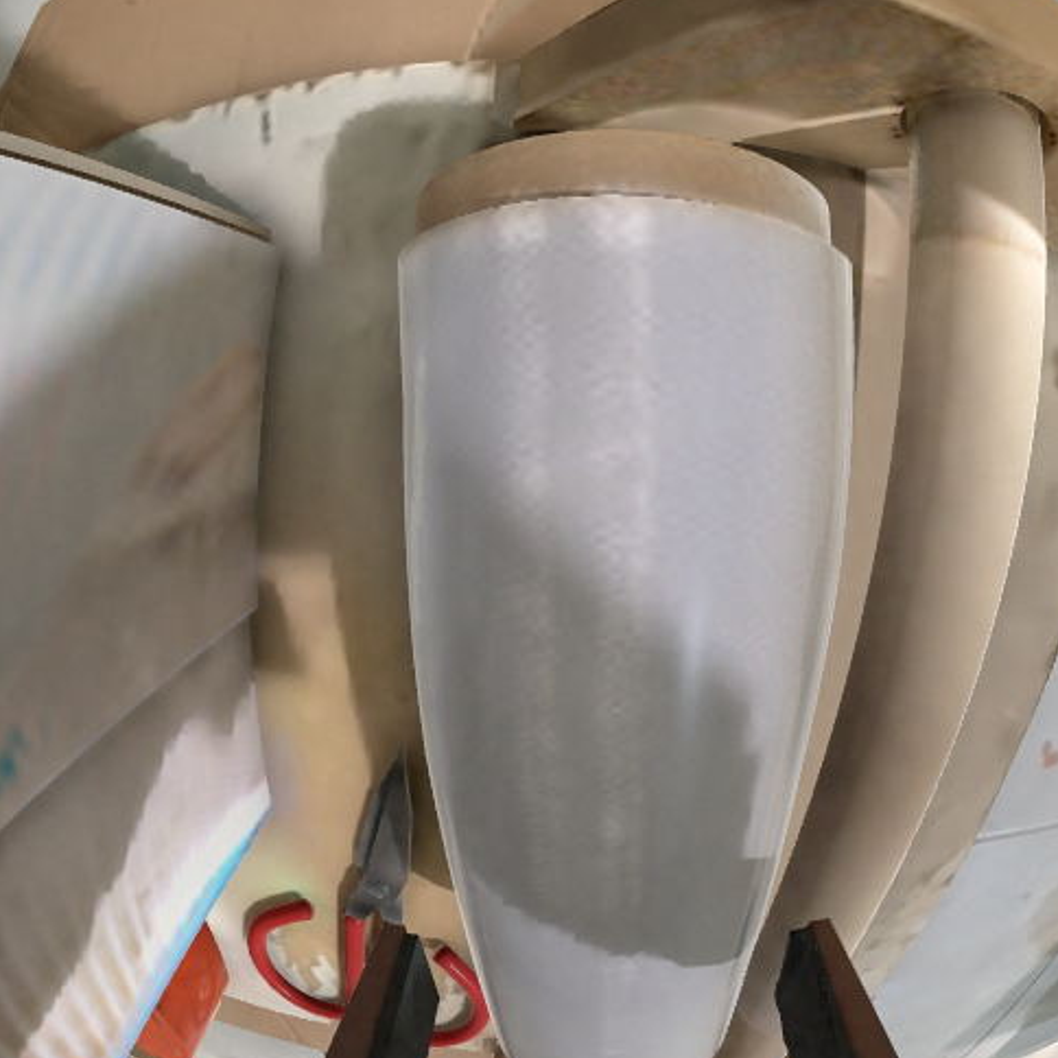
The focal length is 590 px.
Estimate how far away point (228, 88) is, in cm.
11.8
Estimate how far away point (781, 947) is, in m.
0.134
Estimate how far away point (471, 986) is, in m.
0.195
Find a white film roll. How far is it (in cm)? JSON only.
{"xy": [659, 457], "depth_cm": 6.3}
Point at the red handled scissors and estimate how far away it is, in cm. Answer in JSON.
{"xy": [383, 864], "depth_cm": 17.3}
